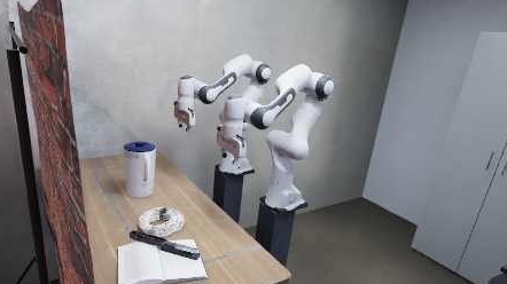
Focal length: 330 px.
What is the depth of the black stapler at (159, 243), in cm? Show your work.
True size: about 28.9 cm
Endpoints: (129, 234), (199, 255)
Size in the image = sqrt((199 - 129)^2 + (255 - 234)^2) = 73 px
Depth = focal length * true size / size in the image = 330 * 28.9 / 73 = 130.6 cm
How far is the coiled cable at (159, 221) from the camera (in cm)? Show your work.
True size: about 19.6 cm
Endpoints: (142, 229), (181, 213)
Size in the image = sqrt((181 - 142)^2 + (229 - 213)^2) = 42 px
Depth = focal length * true size / size in the image = 330 * 19.6 / 42 = 154.0 cm
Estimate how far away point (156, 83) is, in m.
2.245
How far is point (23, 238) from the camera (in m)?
2.115
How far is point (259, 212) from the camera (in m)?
1.842
